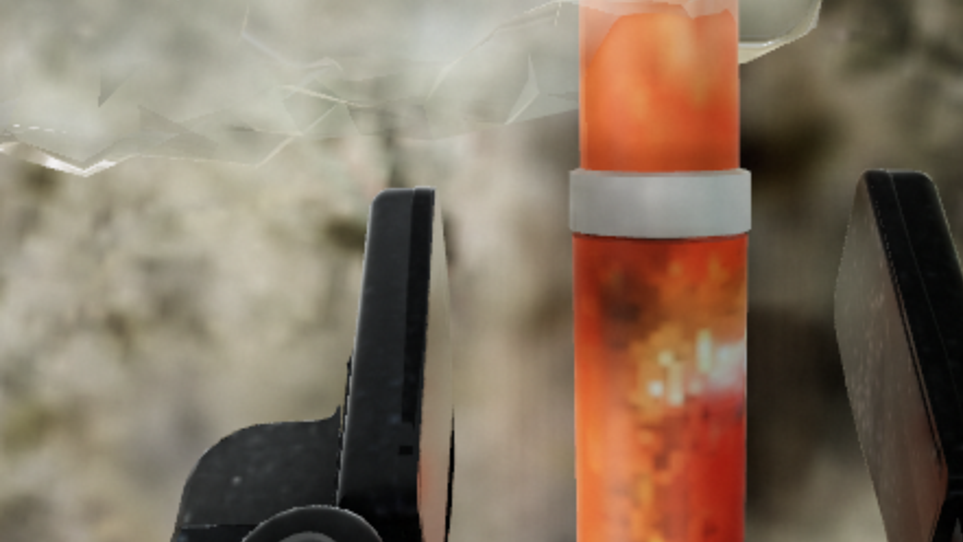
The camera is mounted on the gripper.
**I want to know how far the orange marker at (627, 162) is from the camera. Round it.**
5 inches

